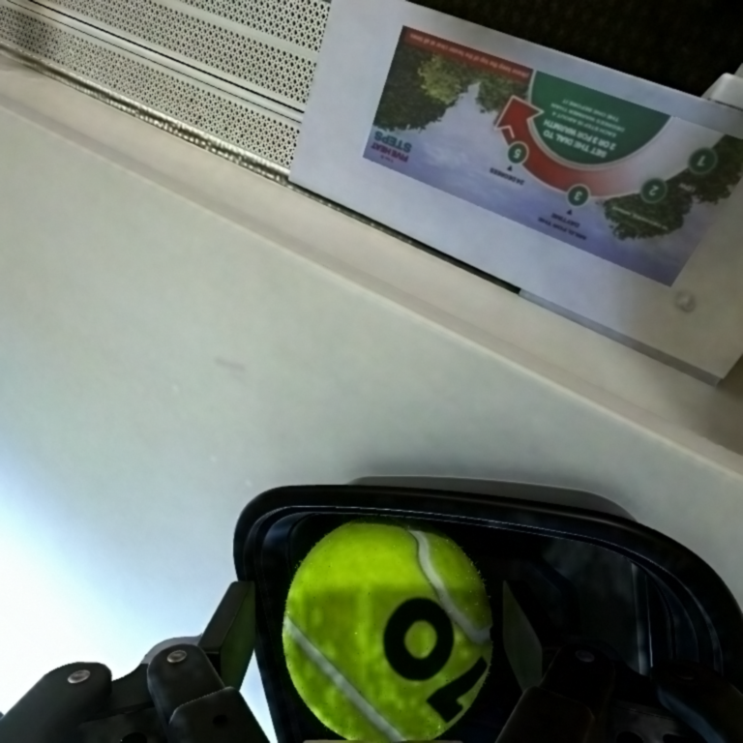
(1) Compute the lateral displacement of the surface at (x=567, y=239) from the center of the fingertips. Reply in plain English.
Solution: Roughly 113mm right.
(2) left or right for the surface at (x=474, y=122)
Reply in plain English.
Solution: Hmm, right.
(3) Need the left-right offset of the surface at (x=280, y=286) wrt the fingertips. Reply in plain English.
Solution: Looks like 36mm left.
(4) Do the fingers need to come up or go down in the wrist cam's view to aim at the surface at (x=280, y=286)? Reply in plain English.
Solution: It's up.
